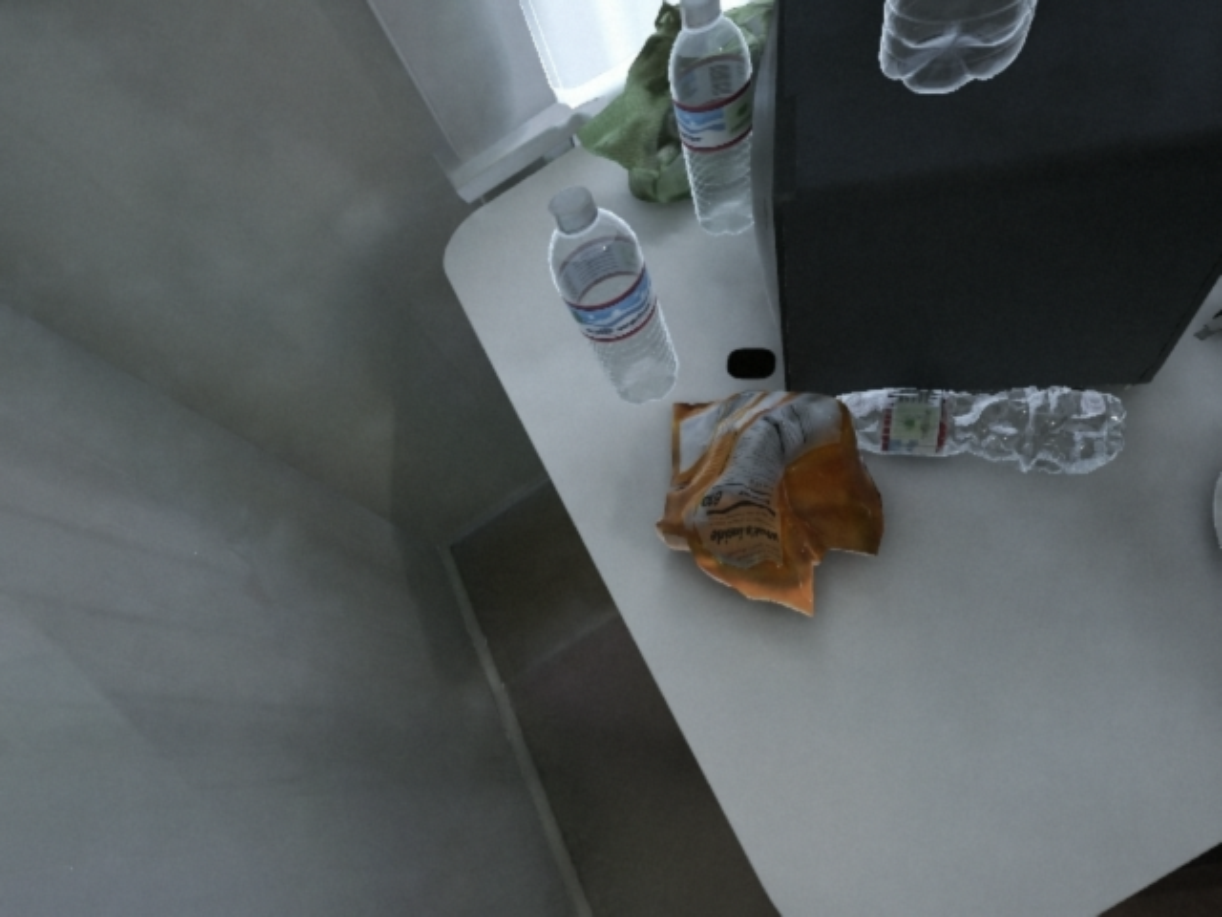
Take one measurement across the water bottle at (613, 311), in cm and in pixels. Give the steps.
Physical size ≈ 6.1 cm
Edge pixels: (578, 329), (654, 291)
Size in pixels = √((654 − 578)² + (329 − 291)²) = 85 px
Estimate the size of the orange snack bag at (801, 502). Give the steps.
Physical size ≈ 14.7 cm
Edge pixels: (670, 484), (881, 514)
Size in pixels = √((881 − 670)² + (514 − 484)²) = 213 px
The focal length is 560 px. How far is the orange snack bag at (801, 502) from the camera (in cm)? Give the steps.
Distance from the camera = focal length × physical size / size in pixels = 560 × 14.7 / 213 = 38.6 cm
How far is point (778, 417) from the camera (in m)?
0.352
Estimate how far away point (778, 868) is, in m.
0.324
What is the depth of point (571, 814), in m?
1.041
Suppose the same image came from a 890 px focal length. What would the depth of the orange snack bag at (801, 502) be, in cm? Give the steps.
Distance from the camera = focal length × physical size / size in pixels = 890 × 14.7 / 213 = 61.4 cm
